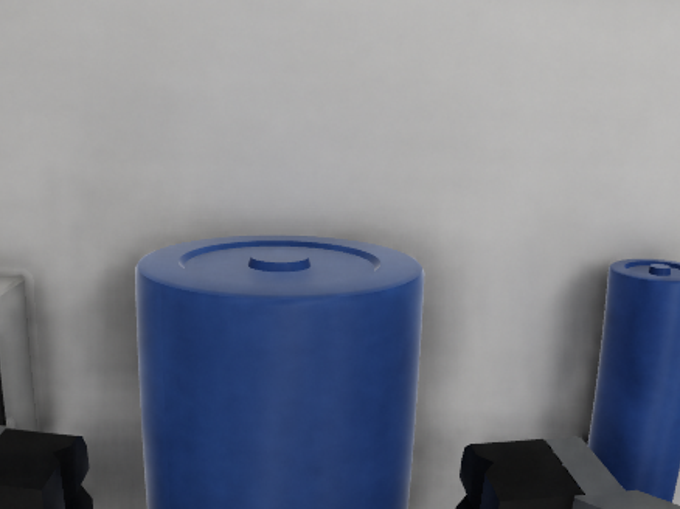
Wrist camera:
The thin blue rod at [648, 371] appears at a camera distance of 0.09 m.
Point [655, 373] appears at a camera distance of 0.09 m.
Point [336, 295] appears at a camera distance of 0.07 m.
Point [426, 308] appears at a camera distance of 0.10 m.
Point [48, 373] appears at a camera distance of 0.10 m.
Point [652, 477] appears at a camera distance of 0.09 m.
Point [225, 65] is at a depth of 0.09 m.
